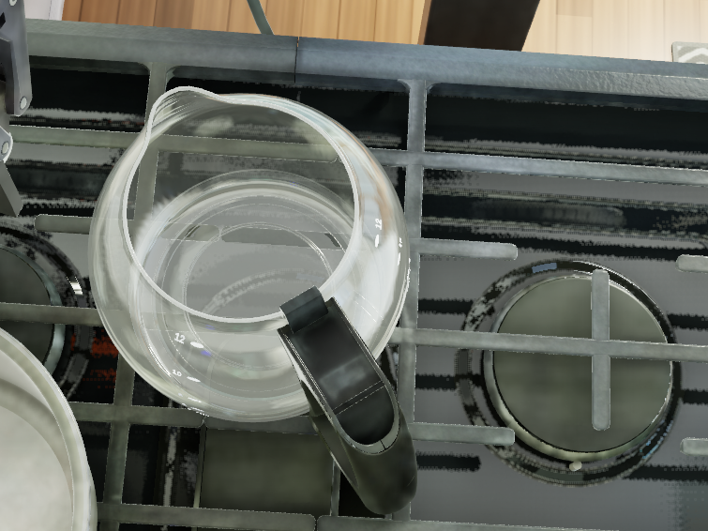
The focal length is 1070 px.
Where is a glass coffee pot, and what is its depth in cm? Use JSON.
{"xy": [226, 158], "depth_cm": 56.7}
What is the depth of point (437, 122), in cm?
65.0
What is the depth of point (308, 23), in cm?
166.4
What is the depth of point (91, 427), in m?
0.620
